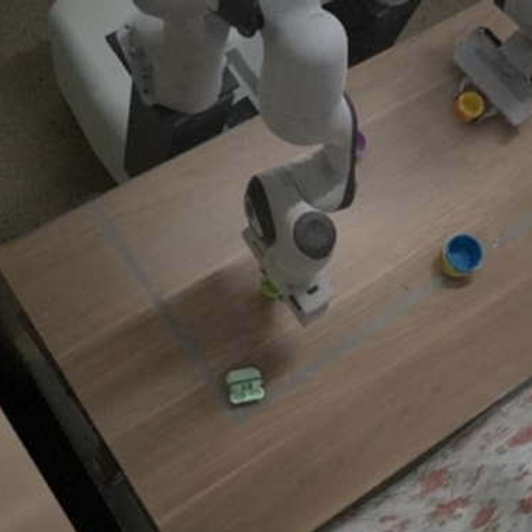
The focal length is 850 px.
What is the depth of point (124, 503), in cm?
229.7
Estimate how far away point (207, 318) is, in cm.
154.1
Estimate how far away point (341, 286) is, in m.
1.615
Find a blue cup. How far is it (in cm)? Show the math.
Position in the image: (463, 245)
Edges: (454, 235), (472, 270)
Size in the image = √((472 - 454)² + (270 - 235)²) = 39 px
Actual size ≈ 7.7 cm
Distance from the camera = focal length × actual size / size in the image = 850 × 7.7 / 39 = 167.8 cm
